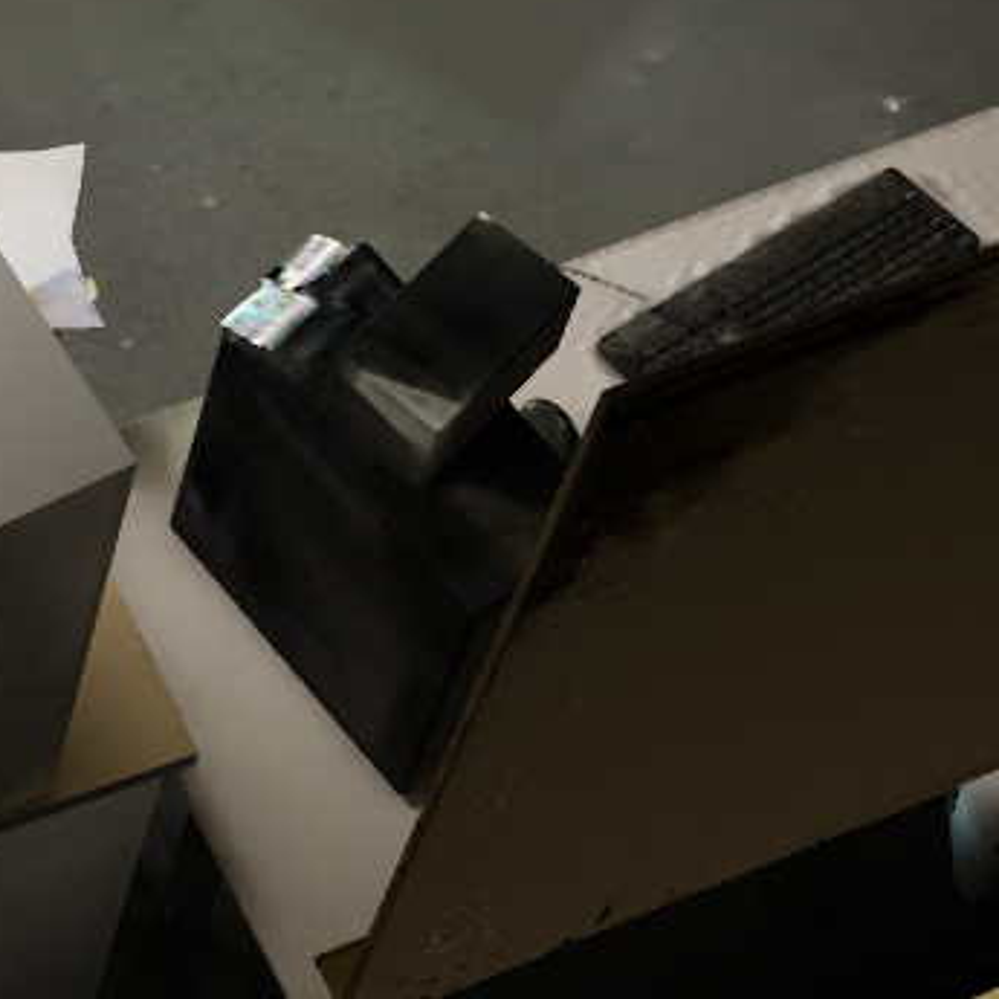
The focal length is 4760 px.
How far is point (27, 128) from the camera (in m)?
6.216
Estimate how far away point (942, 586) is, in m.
4.347
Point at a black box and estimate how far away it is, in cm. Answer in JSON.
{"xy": [389, 380], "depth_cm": 462.2}
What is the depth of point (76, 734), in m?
4.783
